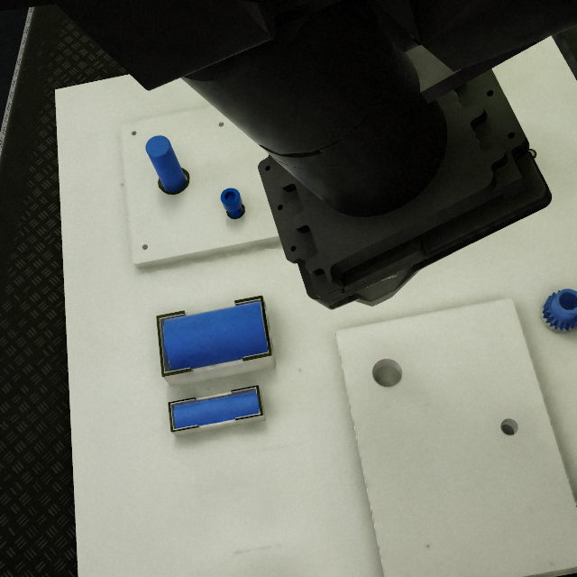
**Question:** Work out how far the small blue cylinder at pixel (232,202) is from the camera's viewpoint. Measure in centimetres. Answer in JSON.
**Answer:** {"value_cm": 48.7}

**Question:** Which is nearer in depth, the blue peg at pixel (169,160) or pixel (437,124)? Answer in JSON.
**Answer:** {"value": "pixel (437,124)"}

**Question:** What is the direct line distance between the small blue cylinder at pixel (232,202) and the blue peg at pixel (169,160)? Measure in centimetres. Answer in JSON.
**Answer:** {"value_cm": 4.7}

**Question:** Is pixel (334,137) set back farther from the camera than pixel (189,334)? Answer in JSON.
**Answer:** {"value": false}

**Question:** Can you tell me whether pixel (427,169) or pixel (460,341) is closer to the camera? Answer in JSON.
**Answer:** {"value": "pixel (427,169)"}

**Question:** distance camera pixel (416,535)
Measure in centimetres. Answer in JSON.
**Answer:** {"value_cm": 41.1}

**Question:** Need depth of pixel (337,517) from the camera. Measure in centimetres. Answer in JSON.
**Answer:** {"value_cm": 43.2}

